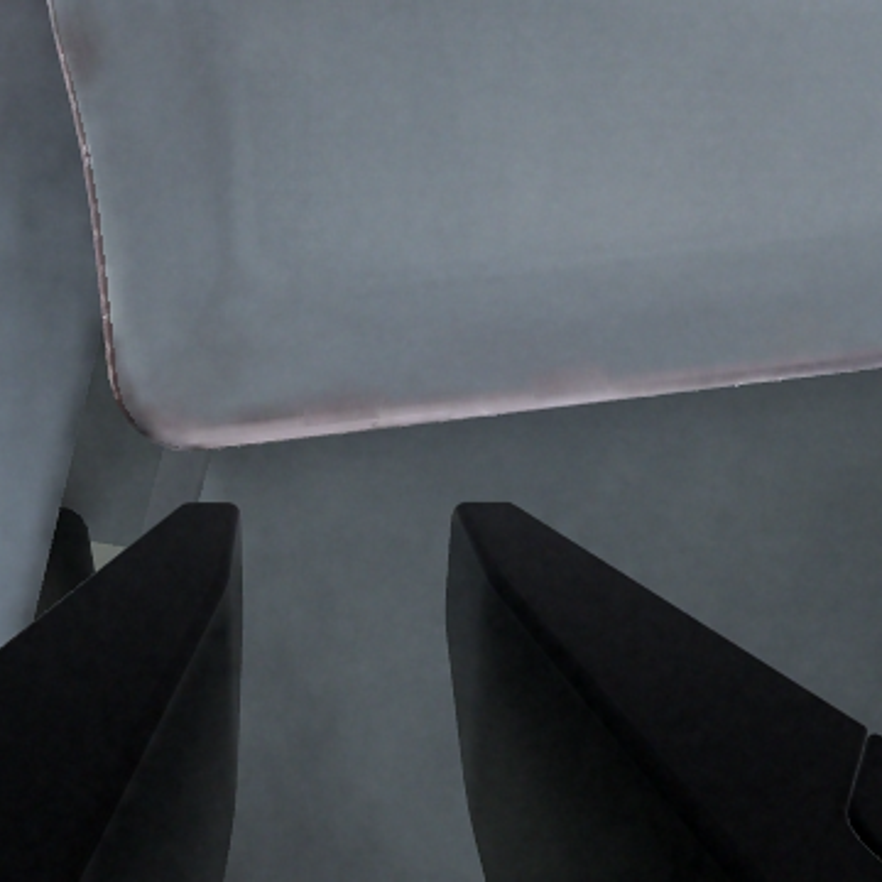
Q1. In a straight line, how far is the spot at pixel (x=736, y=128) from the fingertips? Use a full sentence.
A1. The spot at pixel (x=736, y=128) sits 13.3 centimeters from the gripper's fingertips.

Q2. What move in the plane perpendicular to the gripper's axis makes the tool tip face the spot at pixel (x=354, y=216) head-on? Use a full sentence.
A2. The planar move that aligns the end effector with the spot at pixel (x=354, y=216) is 0.6 centimeters to the right and 0.2 centimeters up.

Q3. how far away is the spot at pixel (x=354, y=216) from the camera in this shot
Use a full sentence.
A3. The camera sees the spot at pixel (x=354, y=216) at a depth of 16.9 centimeters.

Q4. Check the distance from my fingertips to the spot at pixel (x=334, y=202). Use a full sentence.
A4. From the end effector fingertips to the spot at pixel (x=334, y=202) it is 9.7 centimeters.

